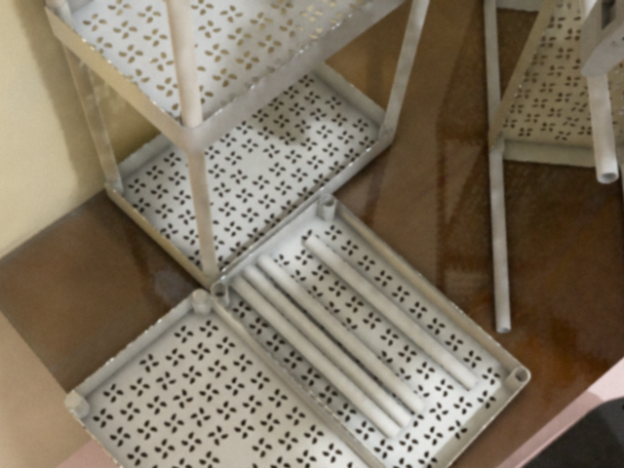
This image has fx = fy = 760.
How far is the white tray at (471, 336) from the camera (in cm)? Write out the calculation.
True size ≈ 33.2 cm
Edges: (274, 234), (472, 440)
Apparent size = √((472 - 274)² + (440 - 234)²) = 286 px
Distance from the camera = focal length × true size / apparent size = 760 × 33.2 / 286 = 88.2 cm
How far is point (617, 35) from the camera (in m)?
0.496
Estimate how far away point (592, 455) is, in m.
1.365
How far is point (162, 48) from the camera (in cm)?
67.8
